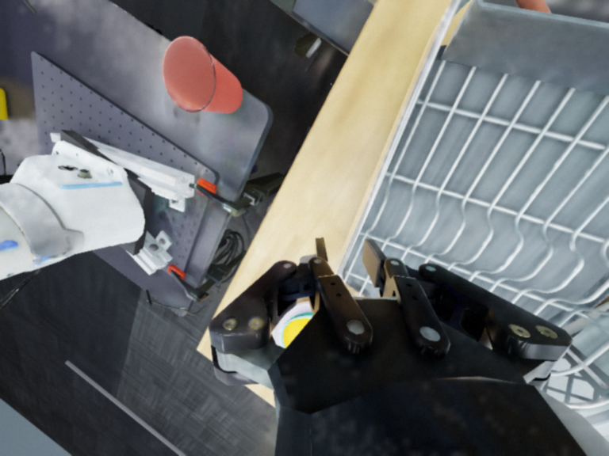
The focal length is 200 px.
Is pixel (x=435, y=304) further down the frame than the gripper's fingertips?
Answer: yes
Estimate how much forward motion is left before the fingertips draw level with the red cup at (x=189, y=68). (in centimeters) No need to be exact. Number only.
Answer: 19
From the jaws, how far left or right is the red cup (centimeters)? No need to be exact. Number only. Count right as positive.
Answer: -20
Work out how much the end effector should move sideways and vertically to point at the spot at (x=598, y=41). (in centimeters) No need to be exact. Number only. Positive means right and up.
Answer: (+15, +14)
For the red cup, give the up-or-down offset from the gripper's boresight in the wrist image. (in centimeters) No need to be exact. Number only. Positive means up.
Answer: +19
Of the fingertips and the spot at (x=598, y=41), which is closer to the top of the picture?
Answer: the spot at (x=598, y=41)
